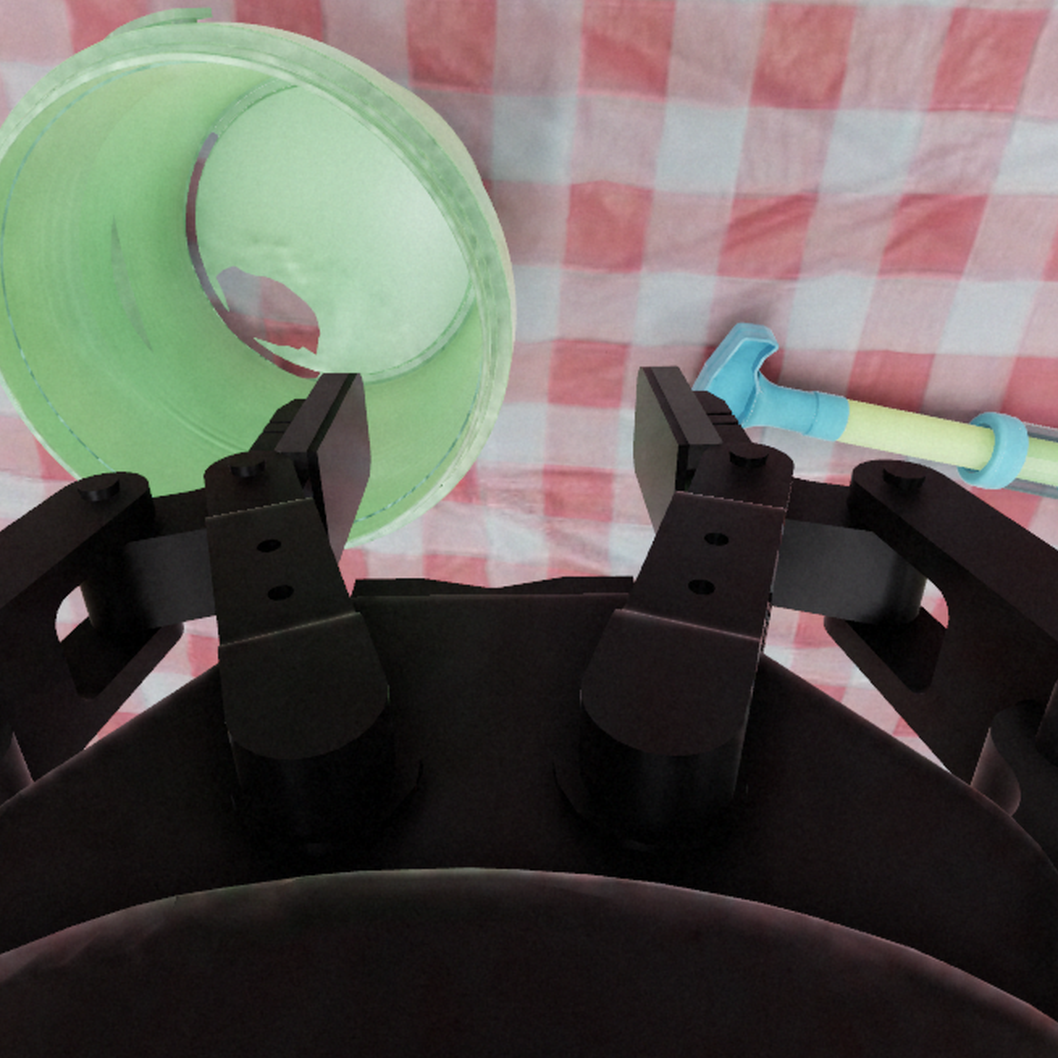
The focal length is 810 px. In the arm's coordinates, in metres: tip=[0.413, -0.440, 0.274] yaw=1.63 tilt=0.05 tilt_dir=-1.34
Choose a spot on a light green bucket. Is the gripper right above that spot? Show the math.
Light green bucket: pixel (348, 147)
Spot straight below the gripper: (525, 231)
Gap right in the image ~ -0.066 m
Gap up in the image ~ 0.032 m
Image right, in the arm's axes = (cos(yaw), sin(yaw)) = (cos(1.63), sin(1.63)) = (-0.059, 0.998)
Image up, in the arm's axes = (-sin(yaw), cos(yaw)) = (-0.998, -0.059)
Move = gap right * image right + gap up * image up = -0.066 * (-0.059, 0.998) + 0.032 * (-0.998, -0.059) = (-0.028, -0.068) m
Goal = tip + move = (0.413, -0.440) + (-0.028, -0.068) = (0.385, -0.508) m
Length of the move = sqrt((-0.028)**2 + (-0.068)**2) = 0.074 m
Lined up (within 0.02 m)? 0.074 >= 0.02, so no
